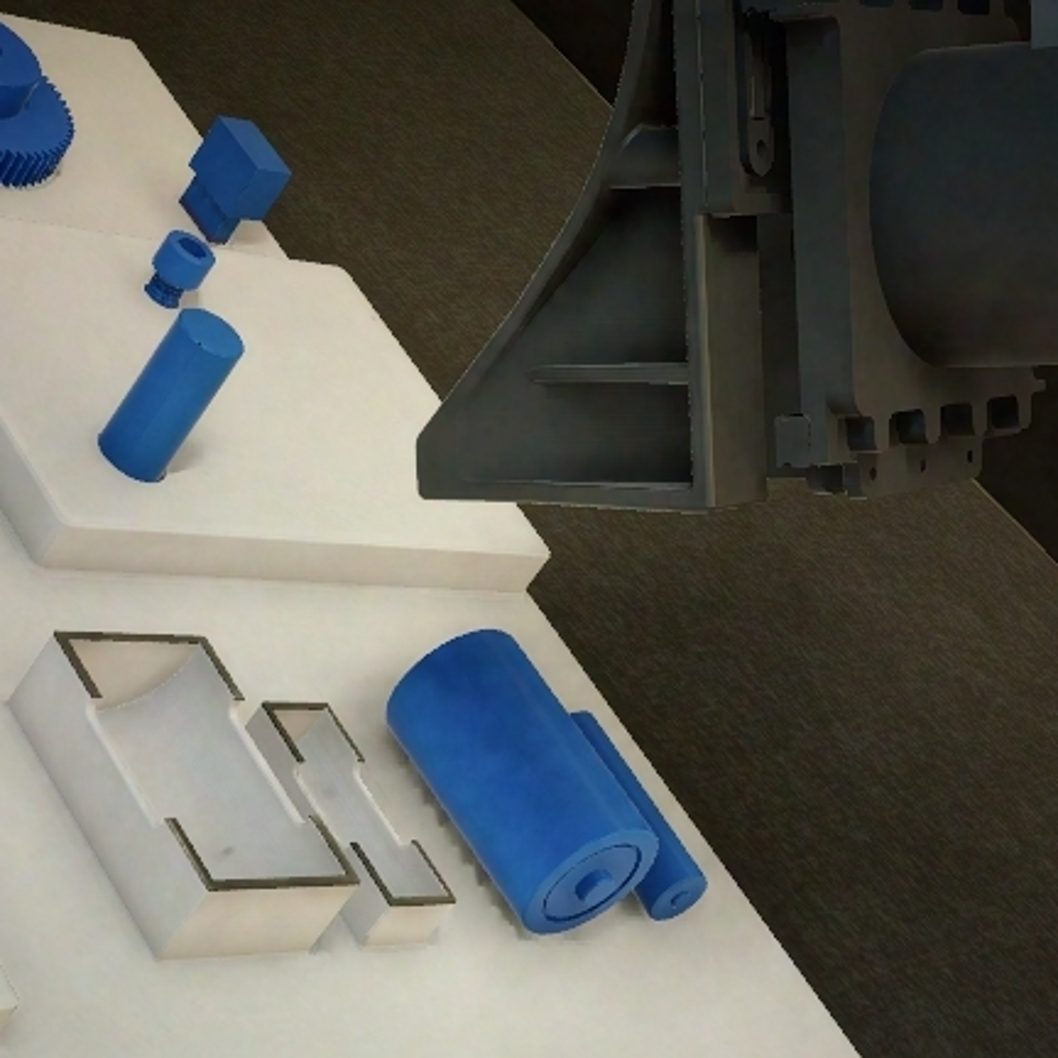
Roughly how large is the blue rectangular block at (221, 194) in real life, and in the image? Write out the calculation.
True size ≈ 2.9 cm
Edge pixels: (198, 229), (262, 135)
Size in the image = √((262 − 198)² + (229 − 135)²) = 114 px
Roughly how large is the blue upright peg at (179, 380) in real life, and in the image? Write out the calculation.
True size ≈ 3.9 cm
Edge pixels: (120, 469), (221, 318)
Size in the image = √((221 − 120)² + (469 − 318)²) = 182 px
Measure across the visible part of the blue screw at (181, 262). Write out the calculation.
True size ≈ 1.8 cm
Edge pixels: (155, 303), (198, 238)
Size in the image = √((198 − 155)² + (303 − 238)²) = 78 px
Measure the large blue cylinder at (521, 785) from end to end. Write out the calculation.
True size ≈ 6.5 cm
Edge pixels: (426, 654), (609, 907)
Size in the image = √((609 − 426)² + (907 − 654)²) = 312 px
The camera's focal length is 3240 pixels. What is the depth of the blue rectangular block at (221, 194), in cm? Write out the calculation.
Depth = focal length × true size / size in the image = 3240 × 2.9 / 114 = 82.4 cm
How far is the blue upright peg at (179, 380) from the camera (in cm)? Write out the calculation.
Depth = focal length × true size / size in the image = 3240 × 3.9 / 182 = 69.4 cm
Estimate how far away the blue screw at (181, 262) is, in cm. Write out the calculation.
Depth = focal length × true size / size in the image = 3240 × 1.8 / 78 = 74.8 cm
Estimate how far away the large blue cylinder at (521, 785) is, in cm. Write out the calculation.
Depth = focal length × true size / size in the image = 3240 × 6.5 / 312 = 67.5 cm
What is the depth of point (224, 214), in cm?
82.2
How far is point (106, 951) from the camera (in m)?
0.590
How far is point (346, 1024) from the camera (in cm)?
61.3
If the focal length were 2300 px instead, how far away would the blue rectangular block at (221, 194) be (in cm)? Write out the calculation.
Depth = focal length × true size / size in the image = 2300 × 2.9 / 114 = 58.5 cm
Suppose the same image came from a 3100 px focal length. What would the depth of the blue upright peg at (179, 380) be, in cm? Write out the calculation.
Depth = focal length × true size / size in the image = 3100 × 3.9 / 182 = 66.4 cm
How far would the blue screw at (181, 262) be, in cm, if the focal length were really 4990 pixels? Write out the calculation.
Depth = focal length × true size / size in the image = 4990 × 1.8 / 78 = 115.2 cm
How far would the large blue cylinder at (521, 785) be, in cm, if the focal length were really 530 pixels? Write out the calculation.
Depth = focal length × true size / size in the image = 530 × 6.5 / 312 = 11.0 cm
